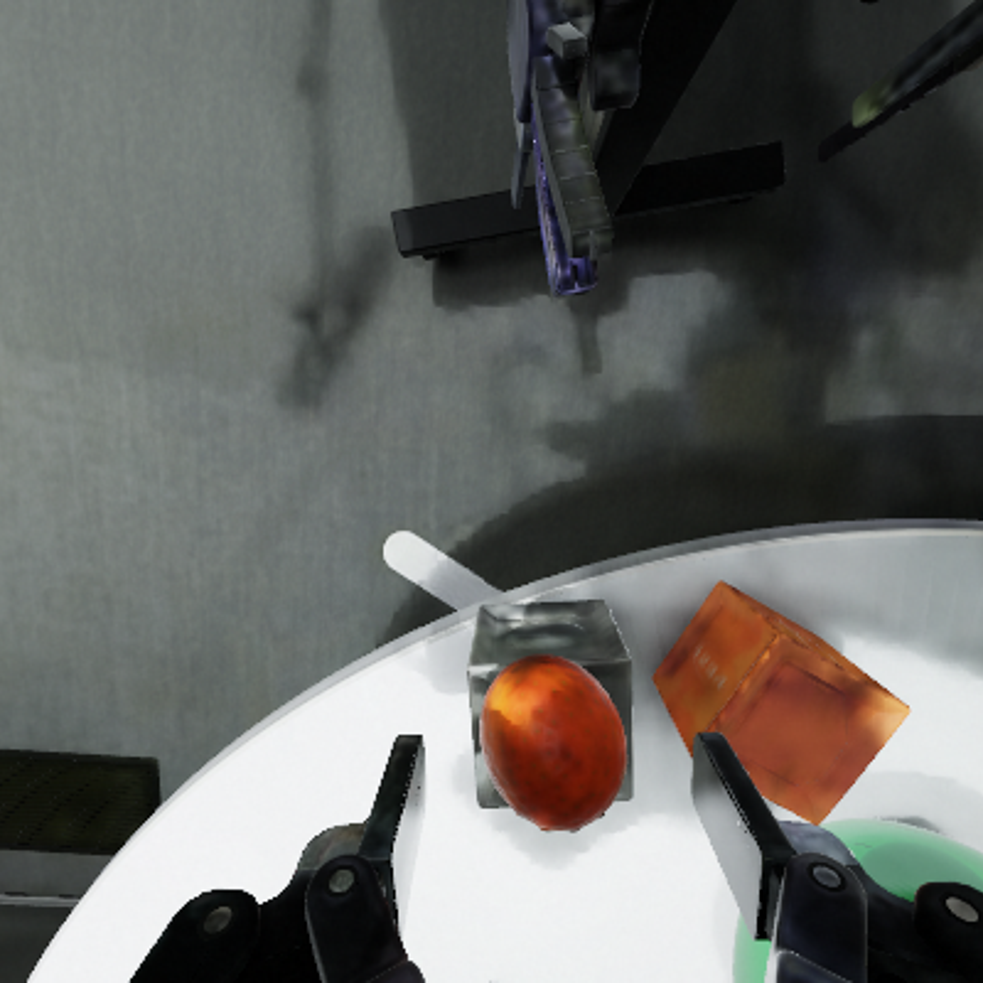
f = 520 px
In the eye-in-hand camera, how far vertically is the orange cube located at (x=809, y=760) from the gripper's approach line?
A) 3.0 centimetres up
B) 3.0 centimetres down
B)
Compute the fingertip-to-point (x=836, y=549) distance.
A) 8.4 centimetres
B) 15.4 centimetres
B)
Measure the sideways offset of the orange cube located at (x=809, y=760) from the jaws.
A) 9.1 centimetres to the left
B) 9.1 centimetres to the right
B)
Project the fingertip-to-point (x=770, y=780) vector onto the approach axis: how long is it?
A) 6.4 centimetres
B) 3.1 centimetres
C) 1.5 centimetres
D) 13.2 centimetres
B)
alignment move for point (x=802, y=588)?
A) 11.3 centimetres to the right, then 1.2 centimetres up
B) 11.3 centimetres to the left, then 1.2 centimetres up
A)
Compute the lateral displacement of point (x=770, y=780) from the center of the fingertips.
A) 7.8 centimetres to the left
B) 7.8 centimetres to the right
B)
